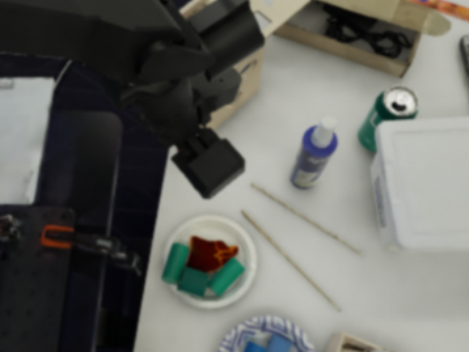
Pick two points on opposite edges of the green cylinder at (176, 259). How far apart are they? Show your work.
True size ≈ 6.6 cm
Edges: (169, 283), (181, 243)
Size in the image = √((181 − 169)² + (283 − 243)²) = 42 px
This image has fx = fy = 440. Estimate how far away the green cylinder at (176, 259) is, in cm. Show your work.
Depth = focal length × true size / size in the image = 440 × 6.6 / 42 = 69.1 cm
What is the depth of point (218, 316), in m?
0.69
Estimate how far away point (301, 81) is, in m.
0.83
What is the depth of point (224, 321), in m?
0.69
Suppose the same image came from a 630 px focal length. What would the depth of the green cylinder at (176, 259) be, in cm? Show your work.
Depth = focal length × true size / size in the image = 630 × 6.6 / 42 = 99.0 cm
